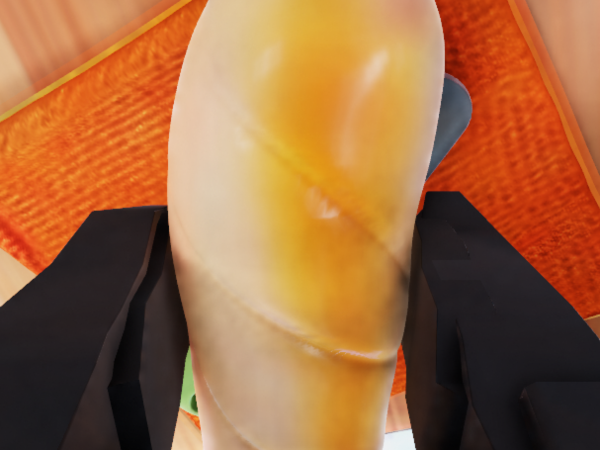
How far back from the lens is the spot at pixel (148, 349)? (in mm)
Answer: 77 mm
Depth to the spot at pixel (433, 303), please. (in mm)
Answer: 75 mm
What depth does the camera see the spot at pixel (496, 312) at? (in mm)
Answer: 73 mm
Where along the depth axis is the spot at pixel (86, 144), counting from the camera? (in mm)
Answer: 127 mm
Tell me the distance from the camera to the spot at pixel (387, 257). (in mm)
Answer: 85 mm
